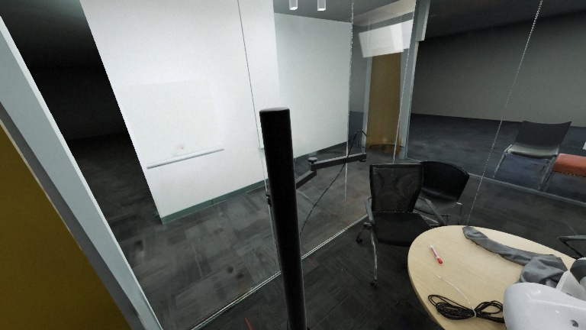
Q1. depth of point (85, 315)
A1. Depth: 1.07 meters.

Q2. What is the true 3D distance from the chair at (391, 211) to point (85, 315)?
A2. About 2.27 meters.

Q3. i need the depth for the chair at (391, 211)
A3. Roughly 1.93 meters from the viewpoint.

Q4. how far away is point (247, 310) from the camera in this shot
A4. Looks like 1.66 meters.

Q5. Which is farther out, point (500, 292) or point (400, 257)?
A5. Point (400, 257) is farther.

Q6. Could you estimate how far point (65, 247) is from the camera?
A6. Its depth is about 0.95 meters.

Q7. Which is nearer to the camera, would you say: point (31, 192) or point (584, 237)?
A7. point (31, 192)

